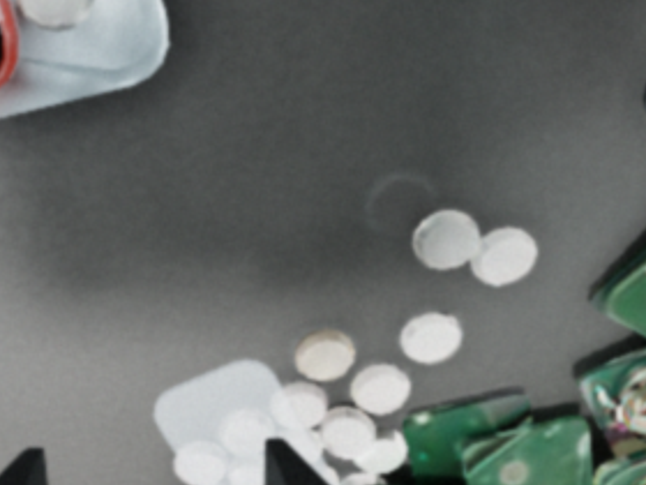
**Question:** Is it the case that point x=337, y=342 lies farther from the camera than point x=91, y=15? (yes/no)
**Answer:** yes

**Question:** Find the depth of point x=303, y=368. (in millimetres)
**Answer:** Roughly 156 mm.

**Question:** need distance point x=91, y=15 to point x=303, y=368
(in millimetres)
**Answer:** Close to 91 mm.

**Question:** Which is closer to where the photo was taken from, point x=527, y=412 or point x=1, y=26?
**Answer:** That's point x=1, y=26.

